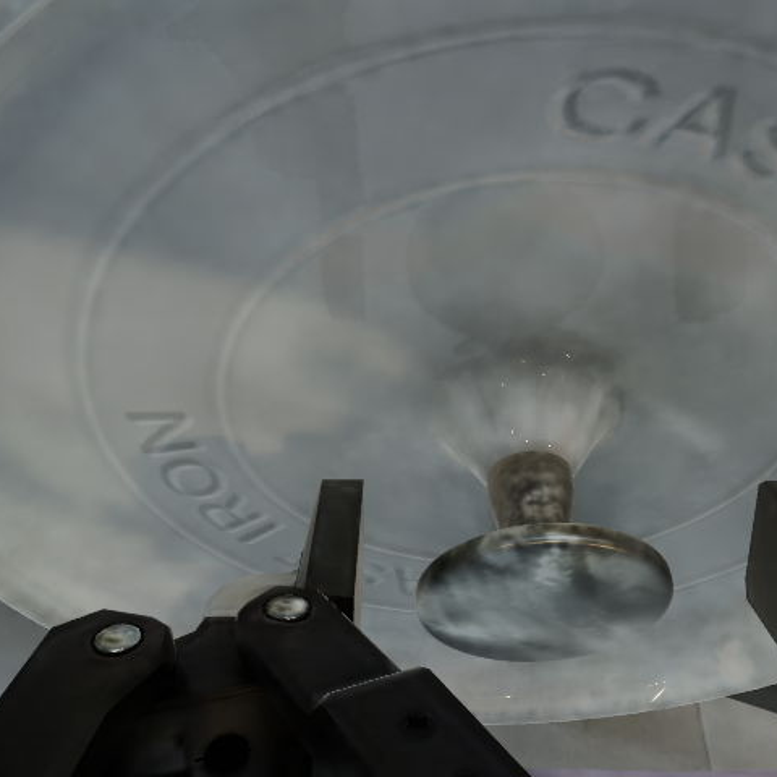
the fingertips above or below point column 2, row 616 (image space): Above
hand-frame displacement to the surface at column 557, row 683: Right by 0.013m / down by 0.074m / forward by 0.059m
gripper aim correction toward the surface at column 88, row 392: Left by 0.078m / up by 0.019m
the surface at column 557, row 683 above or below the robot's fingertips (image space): Below
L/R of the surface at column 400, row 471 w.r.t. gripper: Left
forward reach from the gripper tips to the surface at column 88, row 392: 0.010m
